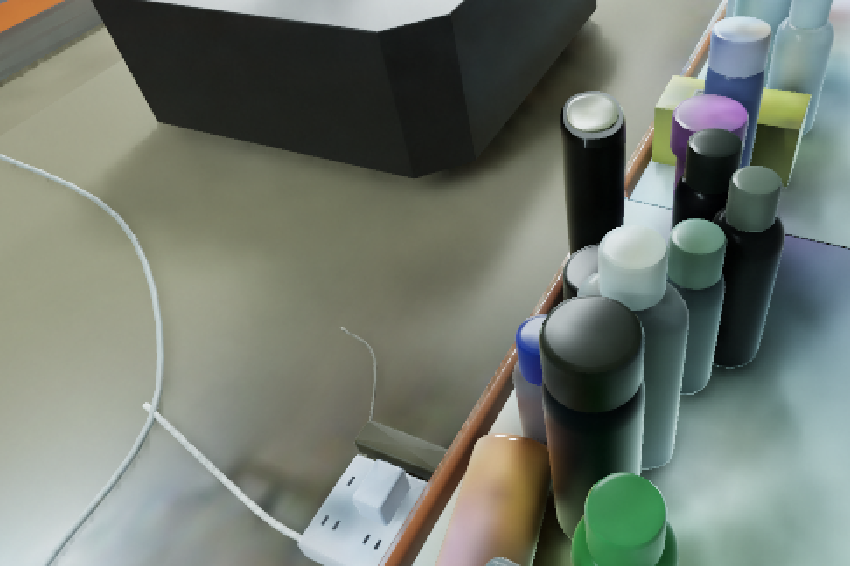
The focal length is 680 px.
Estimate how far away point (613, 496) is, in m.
0.335
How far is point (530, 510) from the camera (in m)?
0.471
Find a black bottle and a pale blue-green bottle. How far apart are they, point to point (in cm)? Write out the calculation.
Black bottle: at (595, 126), depth: about 50.1 cm
Pale blue-green bottle: at (800, 51), depth: about 72.3 cm
Difference across the image: about 27.1 cm
Depth difference = 72.3 - 50.1 = 22.2 cm
Distance = sqrt(difference across the image^2 + depth difference^2) = sqrt(27.1^2 + 22.2^2) = 35.0 cm
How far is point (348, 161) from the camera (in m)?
0.955
